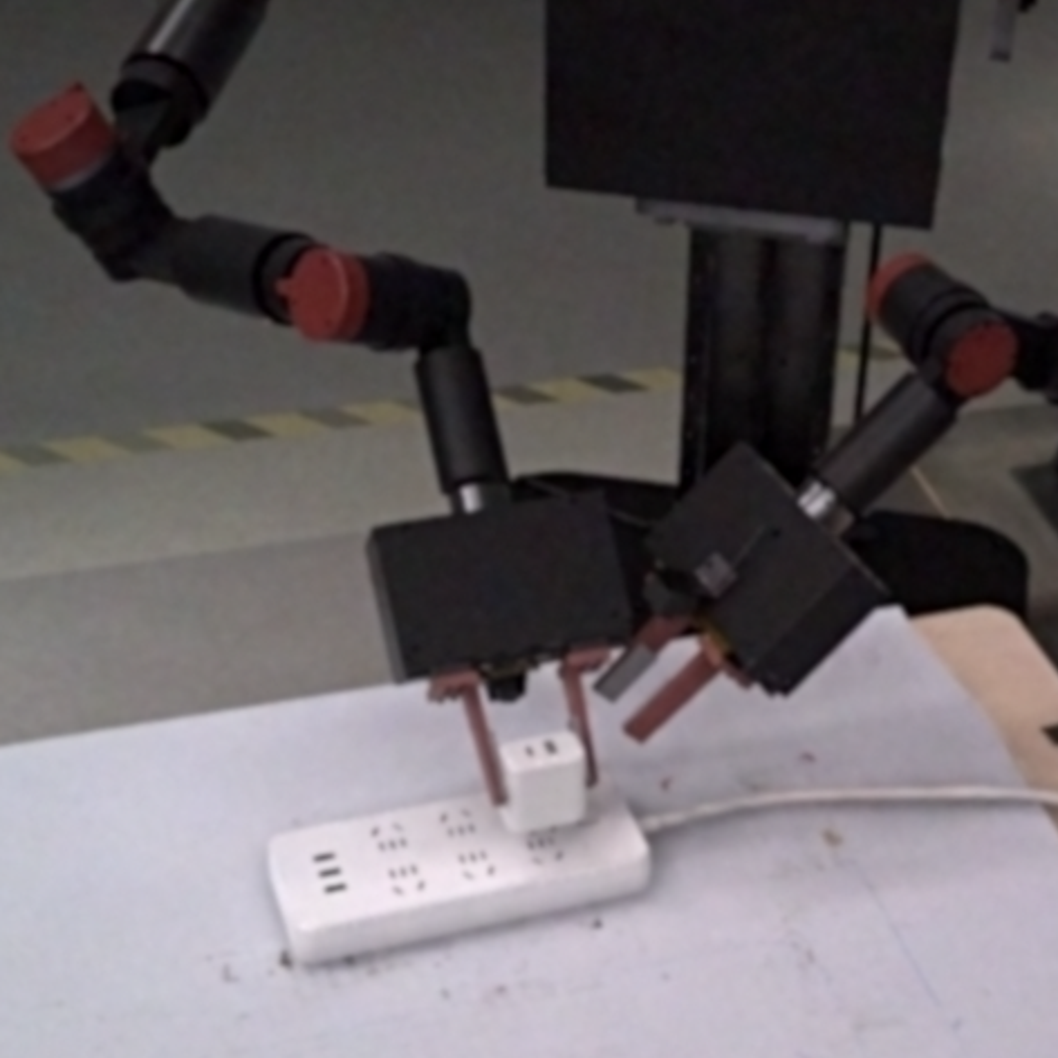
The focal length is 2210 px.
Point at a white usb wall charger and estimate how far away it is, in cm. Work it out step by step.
Location: (554, 790)
Opposite edges: (542, 735), (542, 827)
Apparent size = 827 - 735 = 92 px
Actual size: about 5.4 cm
Depth = focal length * actual size / apparent size = 2210 * 5.4 / 92 = 129.7 cm
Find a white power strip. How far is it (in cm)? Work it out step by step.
Location: (422, 857)
Opposite edges: (278, 902), (658, 825)
Apparent size = sqrt((658 - 278)^2 + (902 - 825)^2) = 388 px
Actual size: about 23.5 cm
Depth = focal length * actual size / apparent size = 2210 * 23.5 / 388 = 133.9 cm
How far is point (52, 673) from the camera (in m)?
2.49
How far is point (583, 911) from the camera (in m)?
1.31
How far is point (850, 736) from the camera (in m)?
1.46
